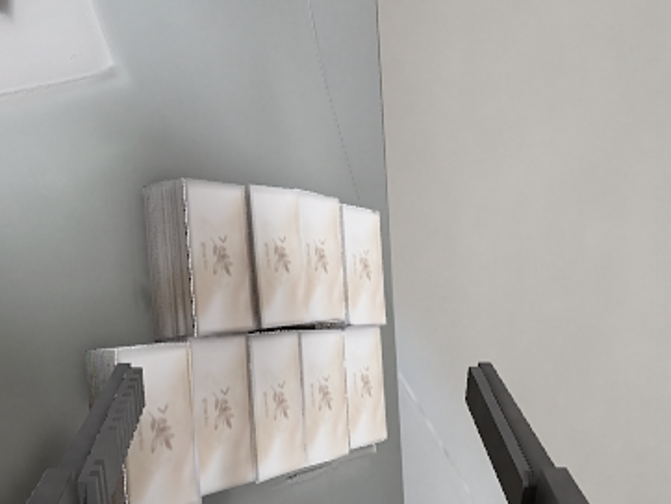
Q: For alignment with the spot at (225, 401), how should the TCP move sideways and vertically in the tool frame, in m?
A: Left by 0.044 m, then down by 0.118 m.
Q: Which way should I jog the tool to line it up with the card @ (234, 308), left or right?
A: Left.
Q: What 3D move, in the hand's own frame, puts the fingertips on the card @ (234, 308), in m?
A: Left by 0.039 m, then down by 0.071 m, then forward by 0.218 m.
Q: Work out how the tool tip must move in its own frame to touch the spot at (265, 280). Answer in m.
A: Left by 0.021 m, then down by 0.063 m, then forward by 0.245 m.
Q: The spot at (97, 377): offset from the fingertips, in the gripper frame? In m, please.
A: Left by 0.105 m, then down by 0.081 m, then forward by 0.152 m.
